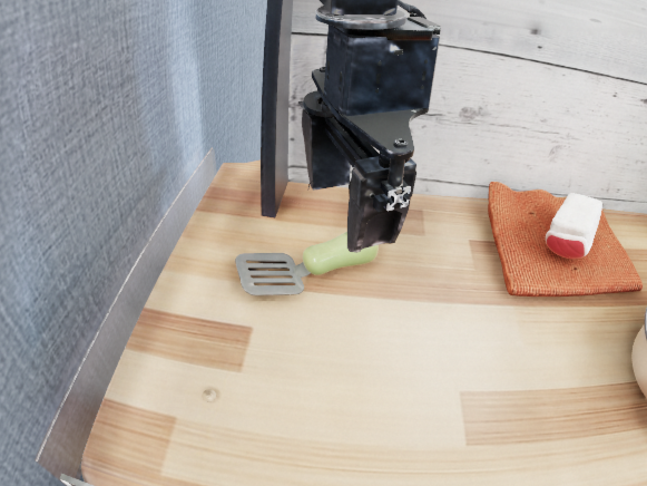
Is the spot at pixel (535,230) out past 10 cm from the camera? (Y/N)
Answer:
Y
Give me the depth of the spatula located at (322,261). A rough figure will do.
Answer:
26 cm
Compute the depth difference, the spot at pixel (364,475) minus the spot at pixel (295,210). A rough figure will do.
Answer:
-14 cm
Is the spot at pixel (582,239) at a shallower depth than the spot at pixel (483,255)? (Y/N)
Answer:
Y
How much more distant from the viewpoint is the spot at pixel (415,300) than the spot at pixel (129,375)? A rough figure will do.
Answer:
4 cm
